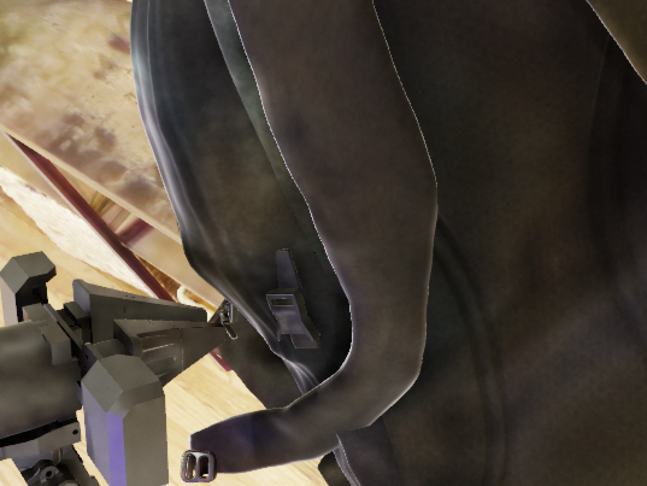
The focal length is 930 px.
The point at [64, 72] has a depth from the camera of 911 millimeters.
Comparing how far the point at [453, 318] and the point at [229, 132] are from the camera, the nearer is the point at [229, 132].
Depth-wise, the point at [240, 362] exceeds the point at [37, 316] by 201 millimeters.
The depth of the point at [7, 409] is 472 millimeters.
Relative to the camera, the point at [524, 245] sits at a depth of 527 millimeters.
